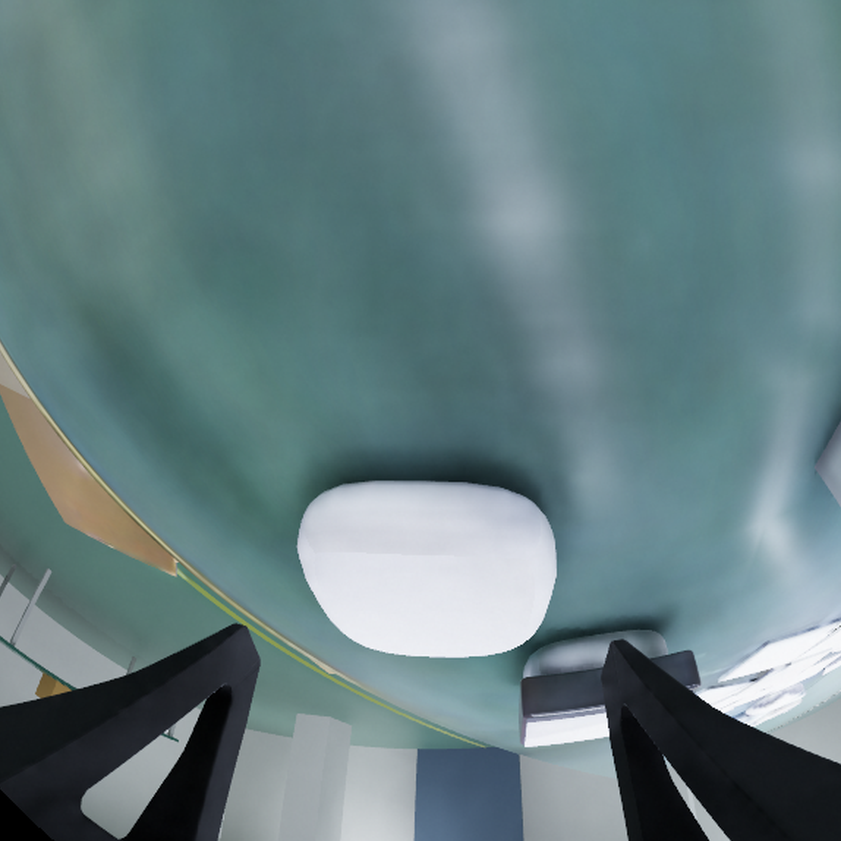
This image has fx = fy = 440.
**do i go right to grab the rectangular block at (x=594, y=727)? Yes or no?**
yes

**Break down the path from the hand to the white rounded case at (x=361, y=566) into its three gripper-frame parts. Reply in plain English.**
The end effector reaches the white rounded case at (x=361, y=566) with its fingertips after moving 14 mm left, 18 mm up and 12 mm forward.

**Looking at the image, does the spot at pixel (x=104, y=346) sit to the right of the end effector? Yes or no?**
no

